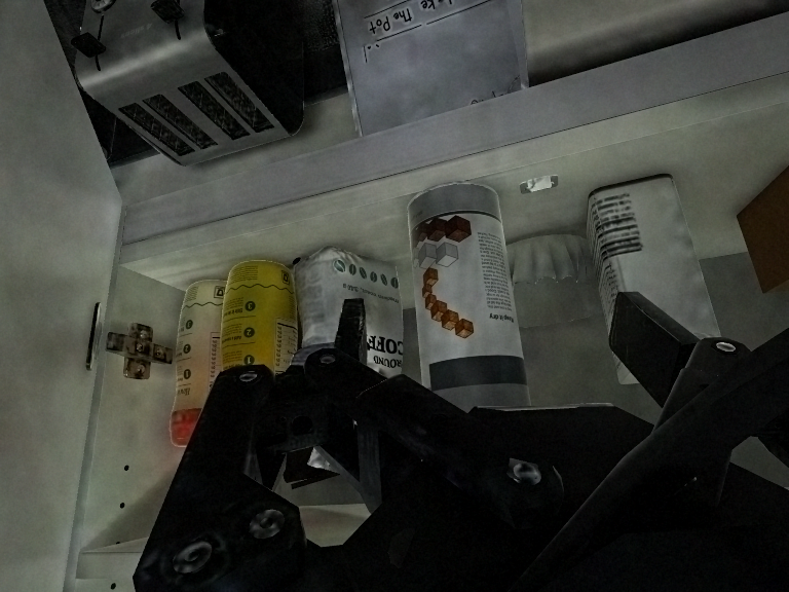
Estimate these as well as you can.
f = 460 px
Lining my fingers up with the spot at pixel (103, 167) takes a sideways move of twenty-nine centimetres to the left.
Lining my fingers up with the spot at pixel (51, 452) takes a sideways move of twenty-seven centimetres to the left.
Lining my fingers up with the spot at pixel (628, 21) takes a sideways move of thirteen centimetres to the right.
Pointing the TCP at the spot at pixel (628, 21) means moving it in the image up.
